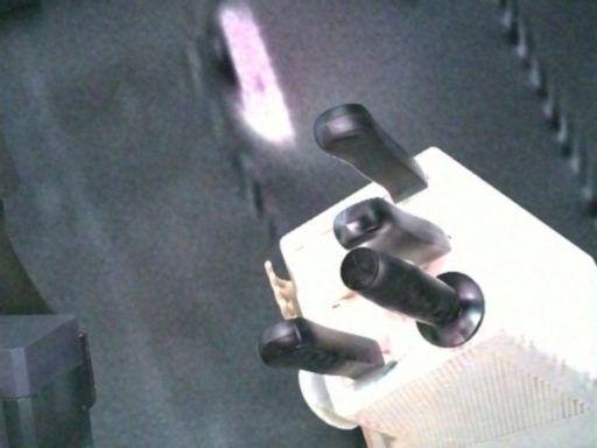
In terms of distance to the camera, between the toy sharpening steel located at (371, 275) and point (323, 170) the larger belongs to point (323, 170).
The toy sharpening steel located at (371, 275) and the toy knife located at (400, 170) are 6.1 cm apart.
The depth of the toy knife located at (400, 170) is 48.6 cm.
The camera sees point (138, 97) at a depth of 68.7 cm.
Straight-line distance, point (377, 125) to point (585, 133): 22.3 cm.
